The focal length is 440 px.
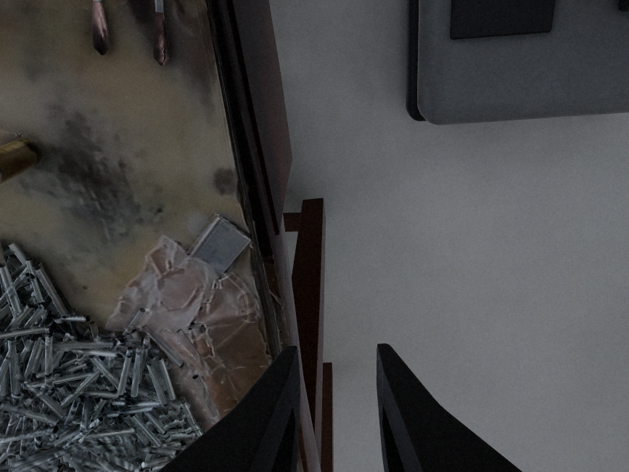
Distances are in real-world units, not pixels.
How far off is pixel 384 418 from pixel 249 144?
157mm

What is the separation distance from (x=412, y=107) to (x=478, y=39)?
0.168m

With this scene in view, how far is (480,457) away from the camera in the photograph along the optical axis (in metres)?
0.061

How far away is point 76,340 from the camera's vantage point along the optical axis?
0.788ft

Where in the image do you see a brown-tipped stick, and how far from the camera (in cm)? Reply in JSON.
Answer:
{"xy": [159, 52], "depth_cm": 17.8}

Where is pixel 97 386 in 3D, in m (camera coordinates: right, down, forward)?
(-0.124, 0.086, 0.256)

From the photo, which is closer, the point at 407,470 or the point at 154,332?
the point at 407,470

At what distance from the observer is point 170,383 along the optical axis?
0.258 m

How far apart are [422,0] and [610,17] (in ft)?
0.909

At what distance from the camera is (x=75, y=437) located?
0.849 ft

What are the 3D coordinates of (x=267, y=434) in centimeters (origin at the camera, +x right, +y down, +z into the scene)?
(-0.8, 3.2, 7.3)

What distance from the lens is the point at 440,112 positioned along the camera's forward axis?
70.4 centimetres

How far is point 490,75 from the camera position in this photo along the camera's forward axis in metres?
0.674

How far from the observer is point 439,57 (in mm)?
668

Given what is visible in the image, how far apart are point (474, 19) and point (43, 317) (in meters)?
0.656

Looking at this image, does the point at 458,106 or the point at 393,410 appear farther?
the point at 458,106

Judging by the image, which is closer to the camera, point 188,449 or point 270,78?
point 188,449

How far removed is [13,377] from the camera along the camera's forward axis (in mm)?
240
